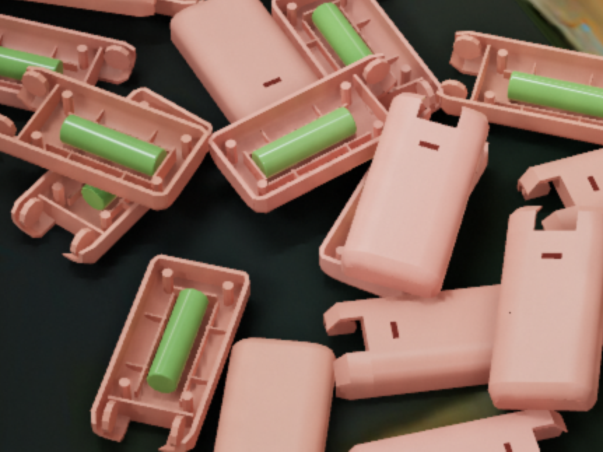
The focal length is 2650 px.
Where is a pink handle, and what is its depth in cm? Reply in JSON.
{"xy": [204, 300], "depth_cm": 117.2}
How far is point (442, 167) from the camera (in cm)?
118.8
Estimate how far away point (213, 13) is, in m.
1.28
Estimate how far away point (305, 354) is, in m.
1.15
